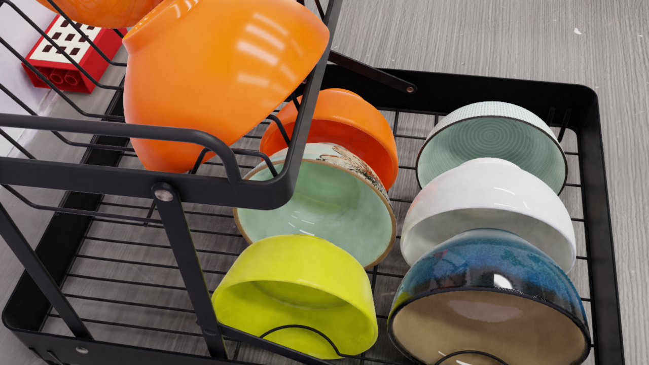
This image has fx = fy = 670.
does the spot at [129, 262] sit further than 90 centimeters away from the lens
Options: Yes | No
Answer: No
In terms of distance to the camera, which is greater: the spot at [562, 108] or the spot at [427, 7]?
Options: the spot at [427, 7] | the spot at [562, 108]
Answer: the spot at [427, 7]
how far behind the spot at [173, 242], depth-wise, is the spot at [341, 198]?
Options: 21 centimeters | 45 centimeters | 10 centimeters | 5 centimeters
Answer: 21 centimeters
